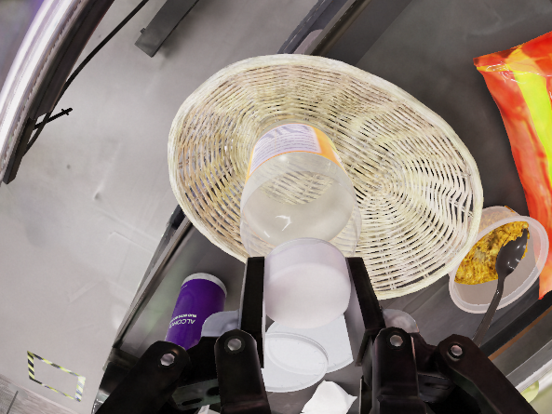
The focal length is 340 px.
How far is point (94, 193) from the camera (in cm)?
119.8
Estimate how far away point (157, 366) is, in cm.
8.6
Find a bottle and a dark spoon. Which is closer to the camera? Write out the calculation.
Bottle: at (279, 191), depth ≈ 14.3 cm
Dark spoon: at (513, 258), depth ≈ 30.1 cm
Compare the depths: 14.3 < 30.1
Answer: bottle
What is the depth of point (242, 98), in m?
0.21
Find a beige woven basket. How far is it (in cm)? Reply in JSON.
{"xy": [316, 71], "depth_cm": 18.2}
